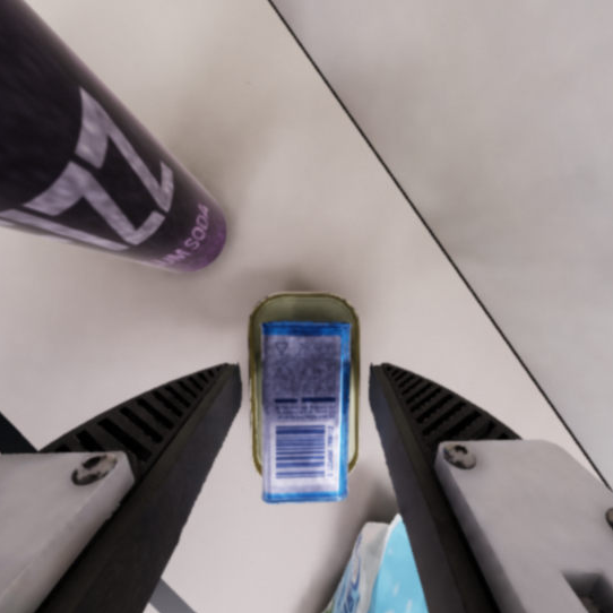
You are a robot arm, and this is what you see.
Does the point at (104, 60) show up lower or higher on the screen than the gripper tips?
higher
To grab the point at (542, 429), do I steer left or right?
right
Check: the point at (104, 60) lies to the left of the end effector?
yes
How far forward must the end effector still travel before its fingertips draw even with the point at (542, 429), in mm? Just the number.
38
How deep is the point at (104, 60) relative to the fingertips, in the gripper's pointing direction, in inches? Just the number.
4.1
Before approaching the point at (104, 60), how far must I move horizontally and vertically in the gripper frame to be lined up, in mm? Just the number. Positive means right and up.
[-124, 172]
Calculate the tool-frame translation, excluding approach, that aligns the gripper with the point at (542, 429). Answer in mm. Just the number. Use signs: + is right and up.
[176, -72]
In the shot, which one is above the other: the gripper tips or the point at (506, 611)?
the gripper tips
